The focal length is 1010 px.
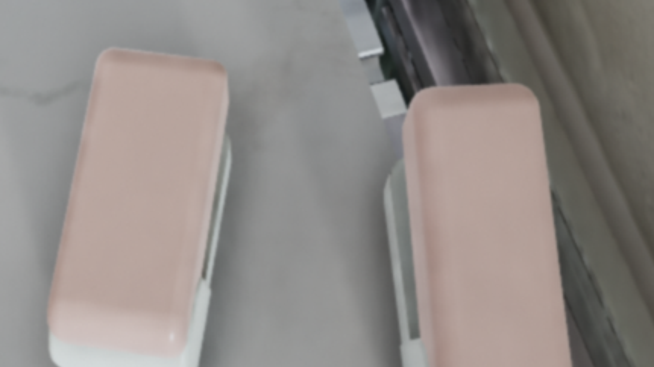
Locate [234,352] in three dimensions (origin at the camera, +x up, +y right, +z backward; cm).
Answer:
(-3.5, -1.9, -20.8)

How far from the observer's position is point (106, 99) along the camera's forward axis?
0.184m

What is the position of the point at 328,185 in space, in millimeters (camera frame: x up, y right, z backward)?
(0, 0, -225)

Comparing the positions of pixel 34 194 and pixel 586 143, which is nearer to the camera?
pixel 34 194

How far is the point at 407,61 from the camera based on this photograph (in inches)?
12.25

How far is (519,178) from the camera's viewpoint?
0.591 ft

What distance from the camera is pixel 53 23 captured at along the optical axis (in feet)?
0.781

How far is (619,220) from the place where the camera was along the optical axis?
278 millimetres

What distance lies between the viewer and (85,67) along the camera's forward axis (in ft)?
0.767

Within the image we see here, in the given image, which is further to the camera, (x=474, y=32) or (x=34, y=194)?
(x=474, y=32)

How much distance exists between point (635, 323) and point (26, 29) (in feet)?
0.547

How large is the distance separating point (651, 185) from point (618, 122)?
0.062ft

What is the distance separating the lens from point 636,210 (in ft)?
0.876

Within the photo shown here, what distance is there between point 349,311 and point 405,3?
0.117 m

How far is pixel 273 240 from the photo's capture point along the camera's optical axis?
0.219 metres

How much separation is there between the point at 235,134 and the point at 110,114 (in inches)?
1.95
